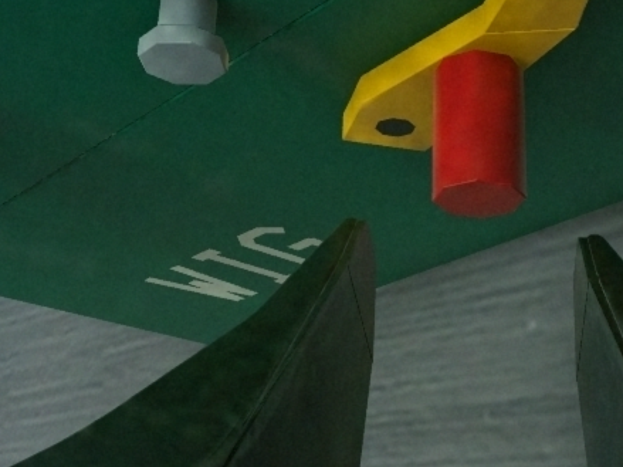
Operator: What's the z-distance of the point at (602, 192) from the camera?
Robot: 210 mm
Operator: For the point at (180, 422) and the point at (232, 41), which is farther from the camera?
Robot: the point at (232, 41)
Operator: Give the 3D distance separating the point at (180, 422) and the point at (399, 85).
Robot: 86 mm
